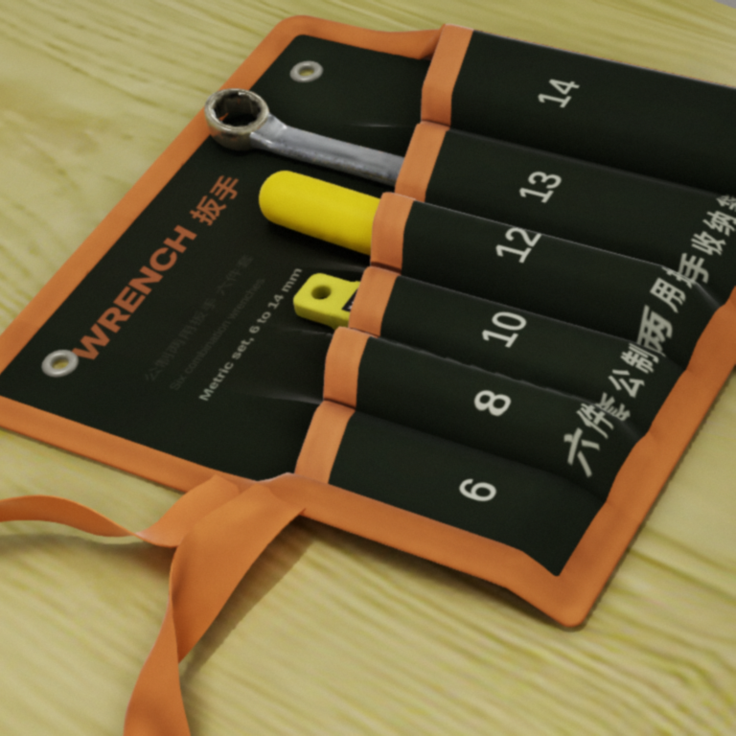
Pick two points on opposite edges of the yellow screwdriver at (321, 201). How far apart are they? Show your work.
Actual size ≈ 1.7 cm
Opposite edges: (311, 235), (328, 183)
Size in pixels = √((328 − 311)² + (235 − 183)²) = 55 px
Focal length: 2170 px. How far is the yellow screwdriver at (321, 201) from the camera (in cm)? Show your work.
Distance = focal length × actual size ÷ size in pixels = 2170 × 1.7 ÷ 55 = 67.1 cm
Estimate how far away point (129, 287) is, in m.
0.67
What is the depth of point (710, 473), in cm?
58.2
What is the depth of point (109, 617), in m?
0.58
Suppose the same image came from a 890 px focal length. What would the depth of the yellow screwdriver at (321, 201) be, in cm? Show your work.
Distance = focal length × actual size ÷ size in pixels = 890 × 1.7 ÷ 55 = 27.5 cm
